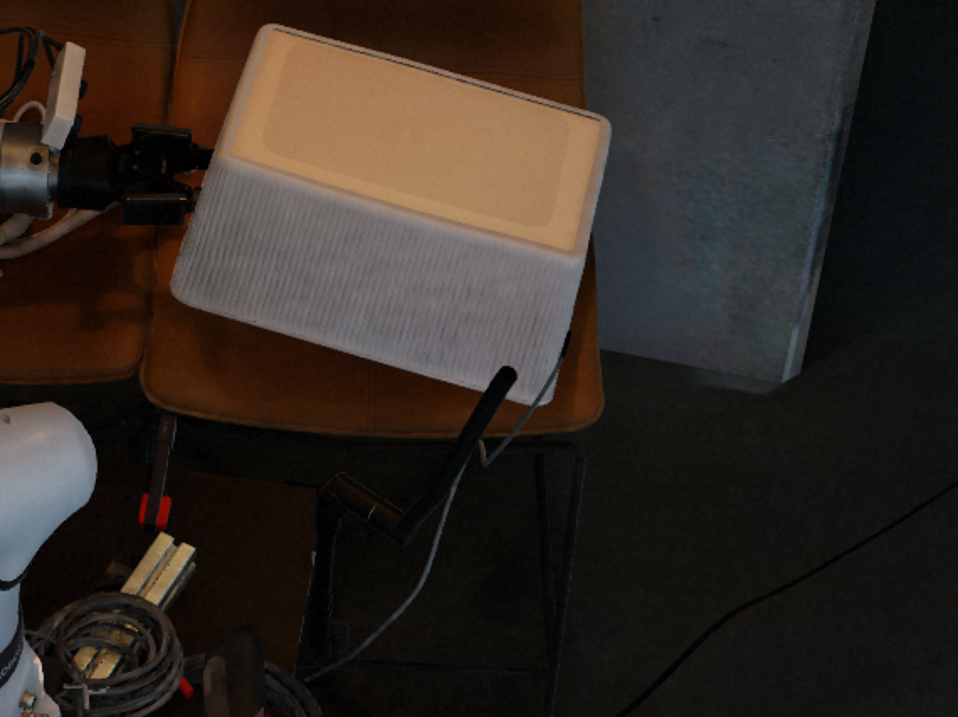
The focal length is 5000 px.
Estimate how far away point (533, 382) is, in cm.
473.6
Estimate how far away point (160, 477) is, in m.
4.742
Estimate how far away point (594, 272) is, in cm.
497.2
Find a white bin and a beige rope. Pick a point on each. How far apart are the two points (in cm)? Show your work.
White bin: pixel (338, 245), depth ≈ 469.1 cm
Beige rope: pixel (34, 245), depth ≈ 496.8 cm
Gap in the image plane ≈ 30.1 cm
Depth gap = 496.8 − 469.1 = 27.7 cm
Distance = √(gap in the image plane² + depth gap²) = √(30.1² + 27.7²) = 40.9 cm
